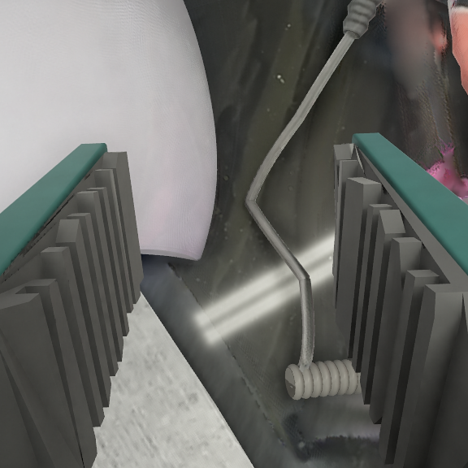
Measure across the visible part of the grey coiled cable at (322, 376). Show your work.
Real size ≈ 1.0 cm
Edge pixels: (321, 361), (324, 396)
Size in the image = √((324 − 321)² + (396 − 361)²) = 35 px
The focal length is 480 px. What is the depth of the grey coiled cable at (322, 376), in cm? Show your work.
Distance from the camera = focal length × real size ÷ size in the image = 480 × 1.0 ÷ 35 = 13.7 cm
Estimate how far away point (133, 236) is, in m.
0.077
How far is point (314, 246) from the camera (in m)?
0.173
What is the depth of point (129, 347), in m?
0.161
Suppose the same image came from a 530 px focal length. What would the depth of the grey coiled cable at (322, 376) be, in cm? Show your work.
Distance from the camera = focal length × real size ÷ size in the image = 530 × 1.0 ÷ 35 = 15.1 cm
